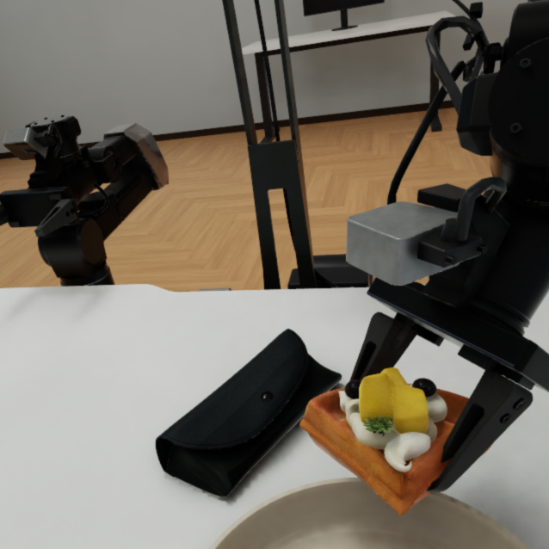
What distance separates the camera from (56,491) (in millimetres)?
408

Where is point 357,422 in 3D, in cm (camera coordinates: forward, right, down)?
(29.5, 4.6, 8.3)

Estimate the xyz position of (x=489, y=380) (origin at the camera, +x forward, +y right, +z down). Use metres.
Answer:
(0.279, 0.110, 0.056)

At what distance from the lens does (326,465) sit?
405 mm

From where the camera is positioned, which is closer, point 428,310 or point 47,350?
point 428,310

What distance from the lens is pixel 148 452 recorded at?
43.8 centimetres

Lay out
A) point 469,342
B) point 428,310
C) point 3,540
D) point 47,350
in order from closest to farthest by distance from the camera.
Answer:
point 469,342
point 428,310
point 3,540
point 47,350

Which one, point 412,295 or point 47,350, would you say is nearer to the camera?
point 412,295

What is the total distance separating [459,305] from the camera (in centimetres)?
28.5

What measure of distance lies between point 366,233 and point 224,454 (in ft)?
0.75

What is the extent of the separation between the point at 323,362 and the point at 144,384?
0.594ft

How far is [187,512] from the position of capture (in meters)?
0.38

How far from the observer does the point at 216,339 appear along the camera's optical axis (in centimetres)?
58.5

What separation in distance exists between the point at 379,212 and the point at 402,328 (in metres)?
0.10

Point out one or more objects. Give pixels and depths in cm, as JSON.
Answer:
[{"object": "triangular pastry", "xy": [416, 427], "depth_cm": 28.7}, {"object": "black folded pouch", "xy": [280, 388], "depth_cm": 43.9}]

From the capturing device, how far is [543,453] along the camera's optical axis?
395mm

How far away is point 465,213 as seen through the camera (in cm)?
22.7

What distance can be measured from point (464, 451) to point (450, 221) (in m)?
0.12
